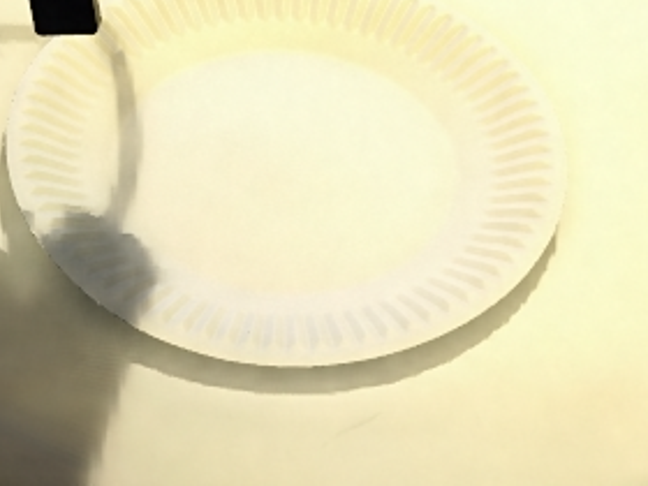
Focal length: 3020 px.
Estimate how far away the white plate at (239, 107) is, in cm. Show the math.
Real size ≈ 22.3 cm
Edge pixels: (6, 164), (566, 164)
Size in the image = 566 - 6 = 560 px
Distance = focal length · real size / size in the image = 3020 · 22.3 / 560 = 120.3 cm
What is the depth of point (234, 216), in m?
1.199
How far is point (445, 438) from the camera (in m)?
1.124
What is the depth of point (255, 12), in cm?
128.2
